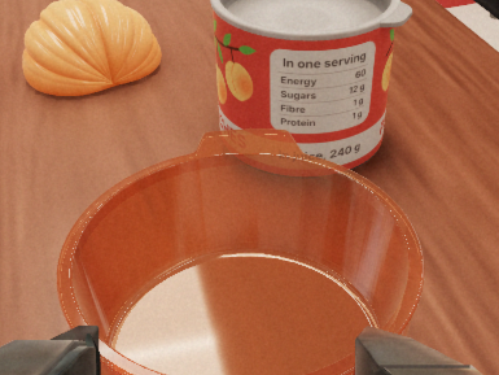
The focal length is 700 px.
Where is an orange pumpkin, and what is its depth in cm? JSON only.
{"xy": [103, 34], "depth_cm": 29.5}
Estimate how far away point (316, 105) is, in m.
0.23
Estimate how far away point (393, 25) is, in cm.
22.3
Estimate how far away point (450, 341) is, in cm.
19.5
